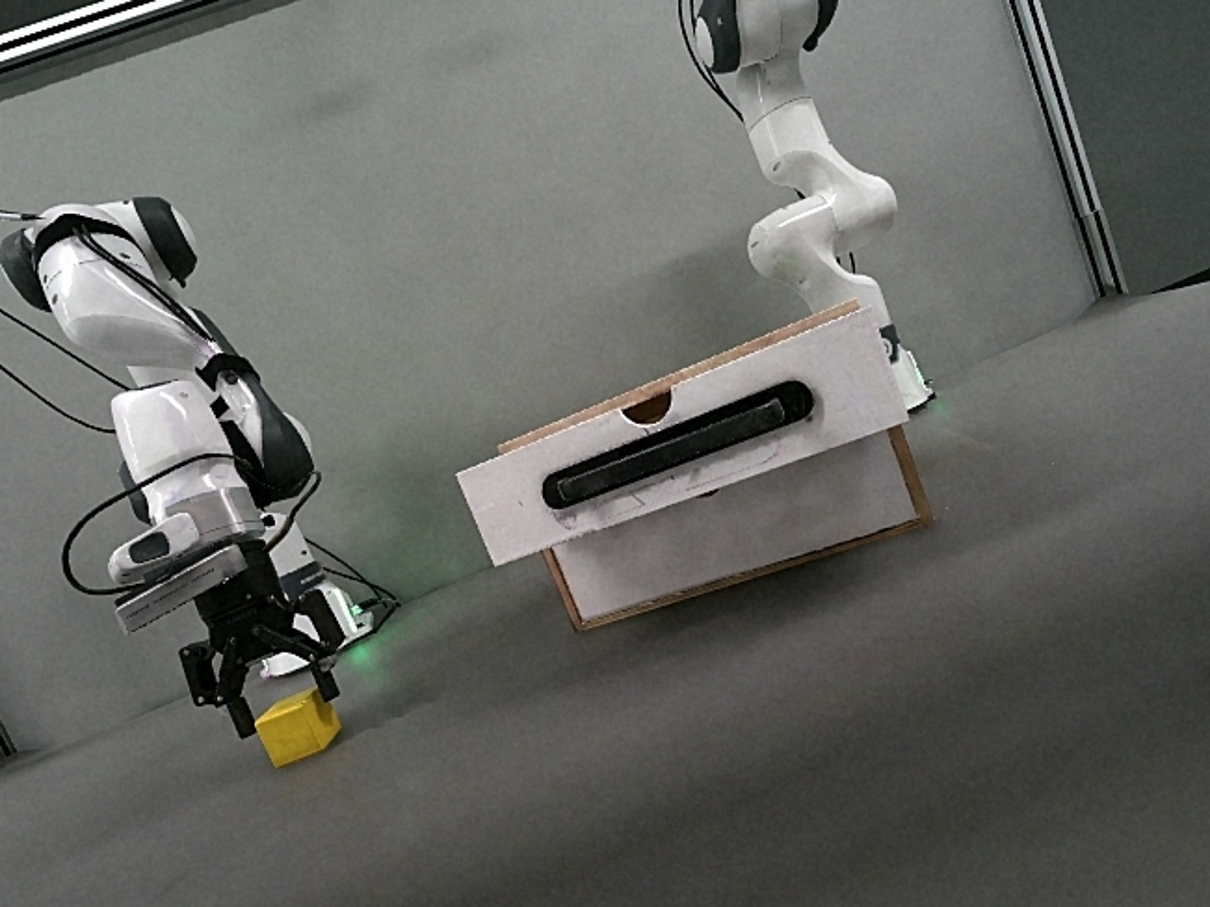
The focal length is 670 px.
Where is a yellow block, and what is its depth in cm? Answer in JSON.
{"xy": [303, 727], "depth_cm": 62.0}
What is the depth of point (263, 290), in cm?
123.4
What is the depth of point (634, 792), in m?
0.36
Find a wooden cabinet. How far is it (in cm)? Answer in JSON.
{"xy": [796, 491], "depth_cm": 59.4}
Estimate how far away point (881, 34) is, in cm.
133.5
